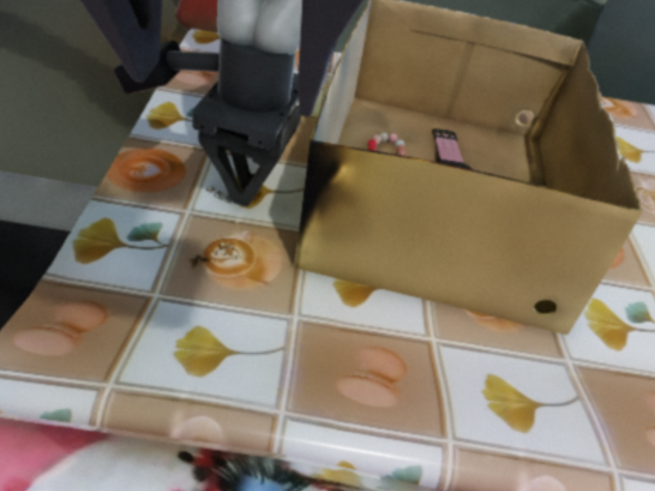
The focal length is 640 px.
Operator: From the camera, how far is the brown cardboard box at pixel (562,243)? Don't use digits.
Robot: four hundred forty-nine millimetres
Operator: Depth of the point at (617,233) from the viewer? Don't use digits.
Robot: four hundred thirty-seven millimetres
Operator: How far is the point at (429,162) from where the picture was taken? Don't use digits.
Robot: four hundred twenty-nine millimetres
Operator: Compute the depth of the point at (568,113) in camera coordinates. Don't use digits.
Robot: six hundred forty-six millimetres
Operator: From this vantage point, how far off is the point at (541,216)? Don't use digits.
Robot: four hundred forty millimetres
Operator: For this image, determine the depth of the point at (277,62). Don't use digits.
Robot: four hundred fifty-eight millimetres
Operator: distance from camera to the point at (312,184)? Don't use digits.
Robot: four hundred fifty-three millimetres
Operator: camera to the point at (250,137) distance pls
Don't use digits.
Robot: four hundred sixty-four millimetres
